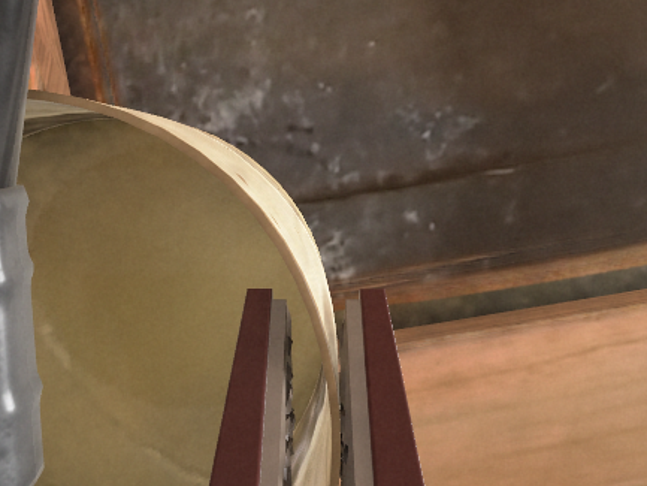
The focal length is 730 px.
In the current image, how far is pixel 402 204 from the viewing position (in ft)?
1.05

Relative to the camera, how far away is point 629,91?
0.32 meters

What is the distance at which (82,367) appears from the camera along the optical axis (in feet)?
0.55

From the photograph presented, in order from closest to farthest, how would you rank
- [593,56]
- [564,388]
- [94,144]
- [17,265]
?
[17,265], [94,144], [564,388], [593,56]

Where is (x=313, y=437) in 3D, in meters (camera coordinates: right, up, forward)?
(-0.002, -0.038, 0.143)

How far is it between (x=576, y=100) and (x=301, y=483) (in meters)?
0.24

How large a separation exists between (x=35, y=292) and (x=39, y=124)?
0.127ft

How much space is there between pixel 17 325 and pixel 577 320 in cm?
23.7

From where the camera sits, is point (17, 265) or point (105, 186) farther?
point (105, 186)

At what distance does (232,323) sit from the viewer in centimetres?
16.6

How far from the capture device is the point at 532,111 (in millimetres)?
316

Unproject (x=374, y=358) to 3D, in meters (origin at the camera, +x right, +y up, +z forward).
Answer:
(0.006, -0.014, 0.091)

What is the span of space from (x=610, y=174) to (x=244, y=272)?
21.3cm

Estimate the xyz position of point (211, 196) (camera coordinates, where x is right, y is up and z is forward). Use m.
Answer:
(-0.025, 0.010, 0.163)

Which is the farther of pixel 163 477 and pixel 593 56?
pixel 593 56

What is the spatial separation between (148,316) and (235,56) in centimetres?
17.6

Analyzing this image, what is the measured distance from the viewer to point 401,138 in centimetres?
31.7

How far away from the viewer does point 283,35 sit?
0.31 m

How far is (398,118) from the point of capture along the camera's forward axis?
316mm

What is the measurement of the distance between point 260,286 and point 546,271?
0.19 m

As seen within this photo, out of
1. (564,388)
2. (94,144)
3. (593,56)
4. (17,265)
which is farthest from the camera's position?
(593,56)

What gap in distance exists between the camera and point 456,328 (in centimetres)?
29.2

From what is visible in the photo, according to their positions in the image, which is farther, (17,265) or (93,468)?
(93,468)
